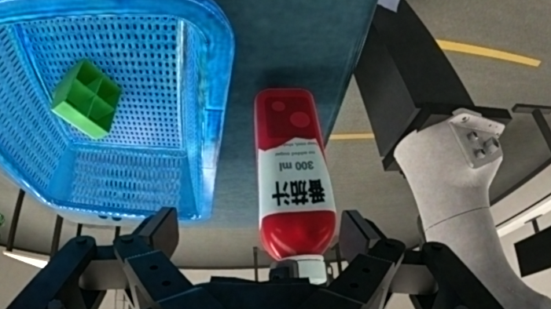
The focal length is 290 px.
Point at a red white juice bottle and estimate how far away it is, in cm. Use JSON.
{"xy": [277, 129], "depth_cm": 25.7}
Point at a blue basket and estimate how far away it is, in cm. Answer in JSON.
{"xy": [211, 44], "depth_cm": 14.7}
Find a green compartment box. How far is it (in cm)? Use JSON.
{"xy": [74, 103], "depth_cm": 27.1}
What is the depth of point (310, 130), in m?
0.26
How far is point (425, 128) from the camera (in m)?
0.38
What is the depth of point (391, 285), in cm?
9.4
